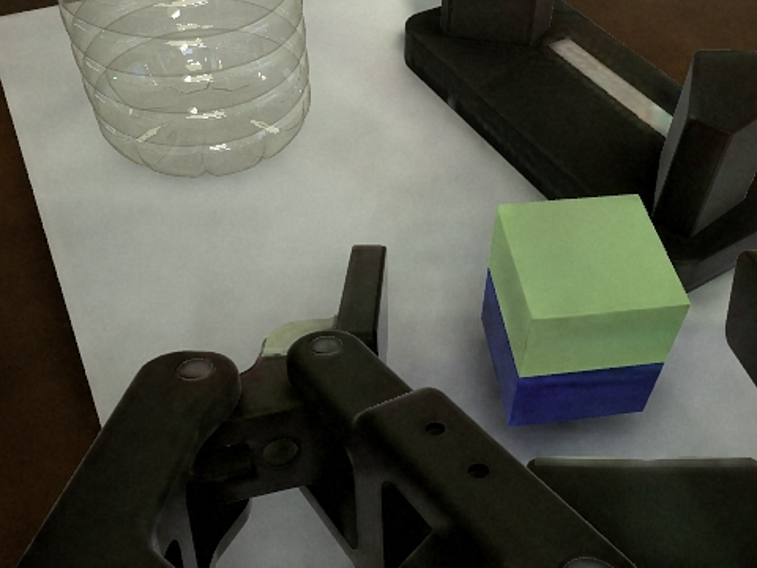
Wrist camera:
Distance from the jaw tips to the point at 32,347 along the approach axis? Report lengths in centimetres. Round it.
2 cm
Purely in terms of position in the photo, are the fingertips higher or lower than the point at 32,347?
higher
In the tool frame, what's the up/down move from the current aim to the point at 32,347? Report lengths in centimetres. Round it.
3 cm down
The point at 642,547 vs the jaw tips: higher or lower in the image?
lower
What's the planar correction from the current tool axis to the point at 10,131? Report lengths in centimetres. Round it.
16 cm left and 0 cm up
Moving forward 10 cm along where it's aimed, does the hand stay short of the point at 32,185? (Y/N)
N
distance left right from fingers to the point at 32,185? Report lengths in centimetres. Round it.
14 cm left
